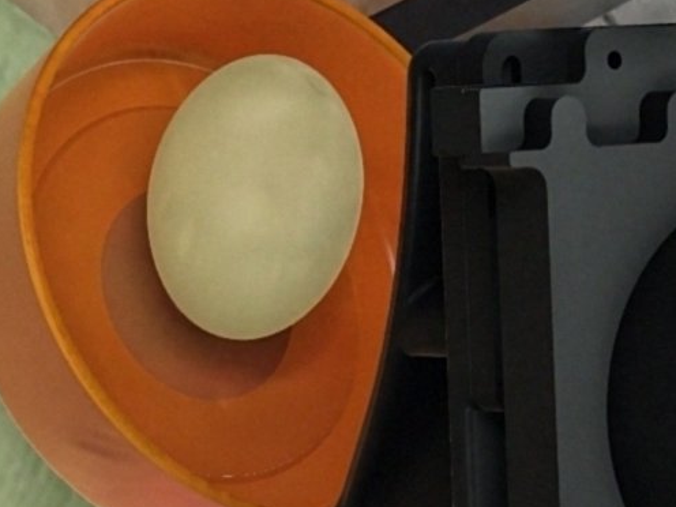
Q1. How much distance separates the camera from the yellow potato near x=251, y=188?
A1. 71.7 cm

Q2. How much distance separates the camera from the surface at x=300, y=195?
A2. 71.9 cm

Q3. How much distance separates the camera from the surface at x=634, y=387?
A3. 61.6 cm

Q4. How much distance separates the camera from the surface at x=473, y=203?
A4. 63.2 cm

Q5. How much distance separates the camera from the surface at x=554, y=228?
A5. 61.4 cm

